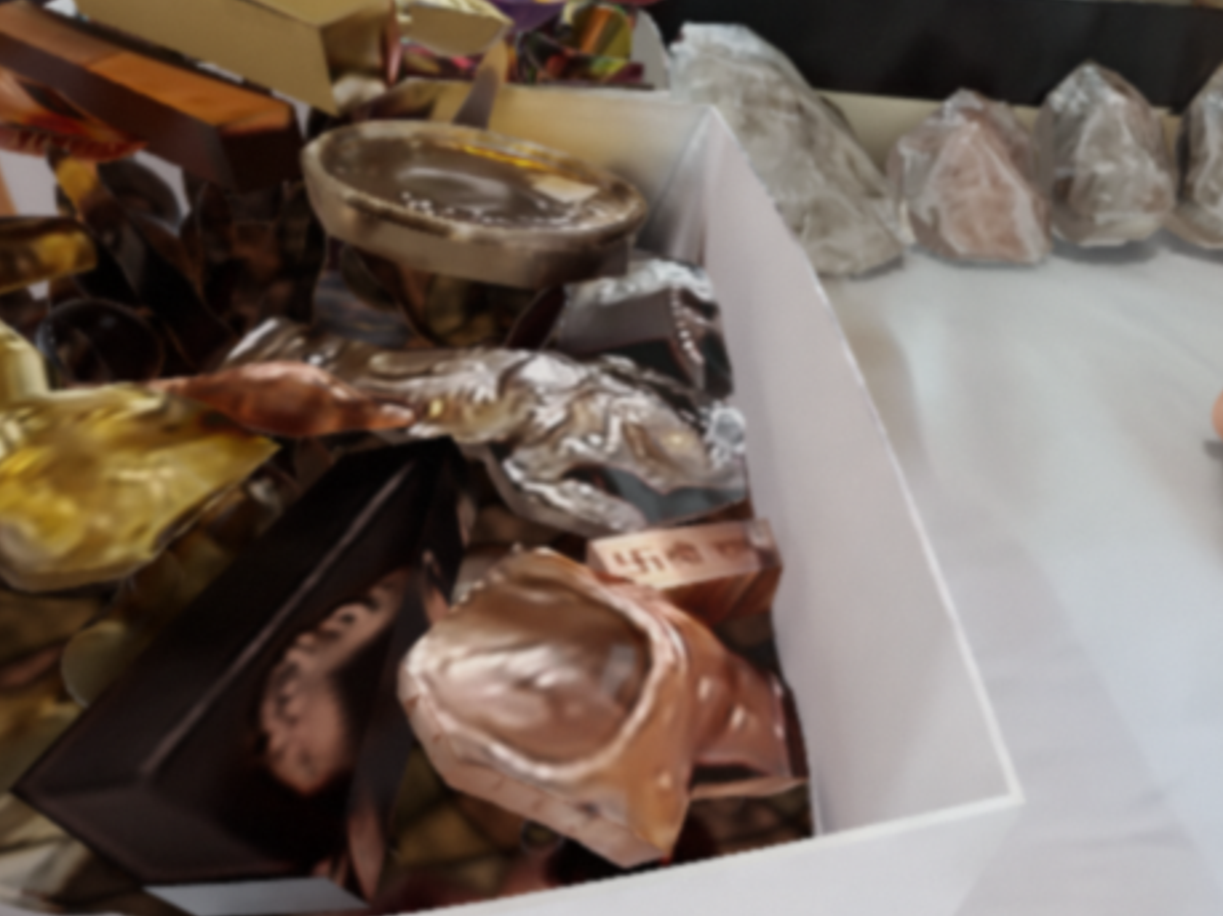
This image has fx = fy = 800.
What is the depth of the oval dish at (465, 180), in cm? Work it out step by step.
Real span ~ 8.9 cm
Edge pixels: (305, 172), (635, 234)
Span in pixels = sqrt((635 - 305)**2 + (234 - 172)**2) = 336 px
Depth = focal length * real span / span in pixels = 800 * 8.9 / 336 = 21.2 cm
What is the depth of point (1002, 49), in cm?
48.4
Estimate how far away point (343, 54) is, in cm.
20.8
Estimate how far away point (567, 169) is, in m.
0.250
